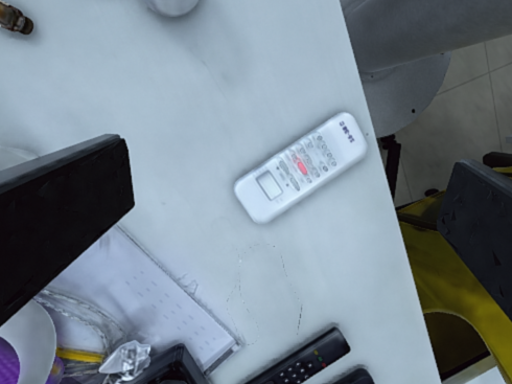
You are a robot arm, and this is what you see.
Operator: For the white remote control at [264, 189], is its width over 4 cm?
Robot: Yes.
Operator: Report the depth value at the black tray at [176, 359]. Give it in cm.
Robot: 30 cm.
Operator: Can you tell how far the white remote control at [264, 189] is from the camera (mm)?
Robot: 292 mm.
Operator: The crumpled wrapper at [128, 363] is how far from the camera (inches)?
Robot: 10 in.
